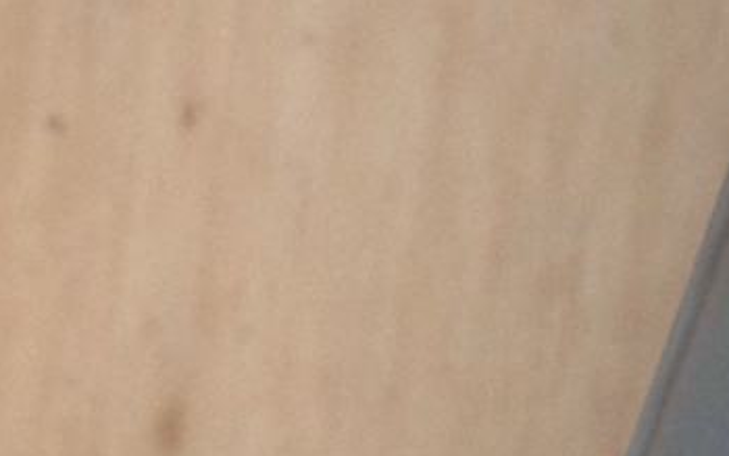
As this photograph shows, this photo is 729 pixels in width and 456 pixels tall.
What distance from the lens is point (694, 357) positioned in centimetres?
24.1

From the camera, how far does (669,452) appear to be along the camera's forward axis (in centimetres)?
23.6

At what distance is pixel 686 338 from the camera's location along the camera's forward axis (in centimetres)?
24.9

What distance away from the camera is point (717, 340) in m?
0.233
